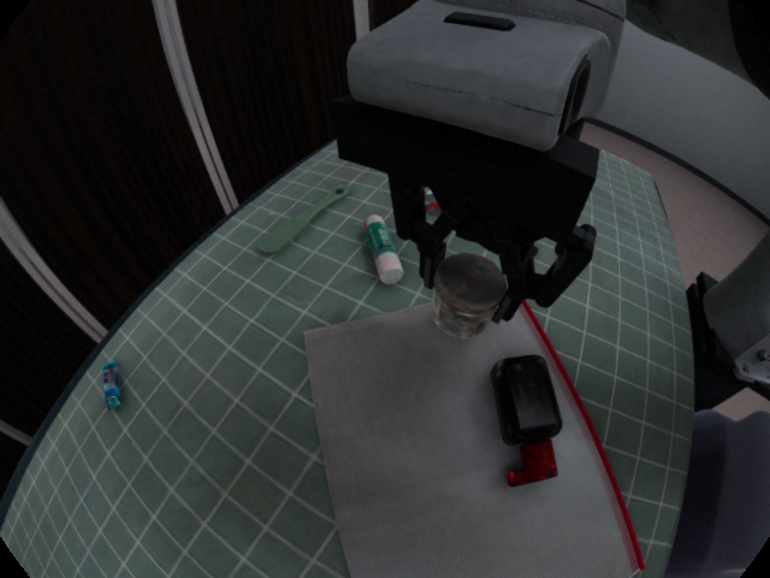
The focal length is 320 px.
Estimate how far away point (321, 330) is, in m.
0.308
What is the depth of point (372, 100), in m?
0.082
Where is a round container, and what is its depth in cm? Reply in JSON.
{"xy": [444, 314], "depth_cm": 24.4}
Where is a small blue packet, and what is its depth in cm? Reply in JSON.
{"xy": [111, 384], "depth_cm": 24.6}
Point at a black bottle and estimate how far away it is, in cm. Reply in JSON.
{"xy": [522, 397], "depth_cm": 22.8}
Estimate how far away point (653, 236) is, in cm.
39.6
